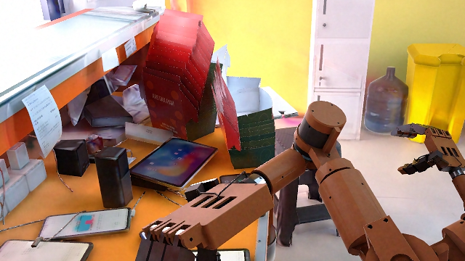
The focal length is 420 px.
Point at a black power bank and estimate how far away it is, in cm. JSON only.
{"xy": [113, 177], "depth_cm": 90.1}
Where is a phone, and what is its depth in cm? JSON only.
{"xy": [107, 218], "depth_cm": 89.0}
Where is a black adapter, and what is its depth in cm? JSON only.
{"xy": [69, 161], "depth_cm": 105.6}
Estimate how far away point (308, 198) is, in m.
2.436
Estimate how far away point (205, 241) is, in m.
0.538
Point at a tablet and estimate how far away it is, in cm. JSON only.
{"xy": [154, 175], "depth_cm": 97.9}
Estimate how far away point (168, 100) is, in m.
1.210
